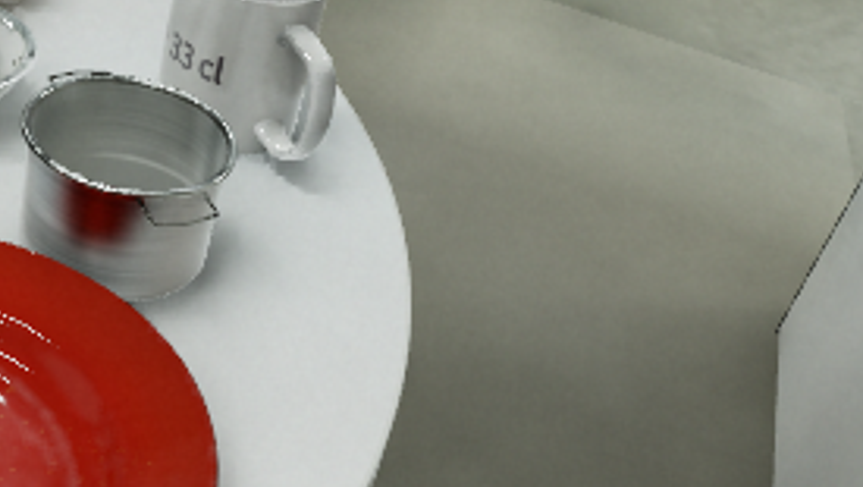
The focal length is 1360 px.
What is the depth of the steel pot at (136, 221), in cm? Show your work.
Real size ≈ 9.1 cm
Edges: (25, 153), (218, 216)
Apparent size = √((218 − 25)² + (216 − 153)²) = 203 px
Distance = focal length × real size / apparent size = 1360 × 9.1 / 203 = 61.0 cm
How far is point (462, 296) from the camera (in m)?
1.95
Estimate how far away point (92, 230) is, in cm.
59.8
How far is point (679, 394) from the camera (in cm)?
189.7
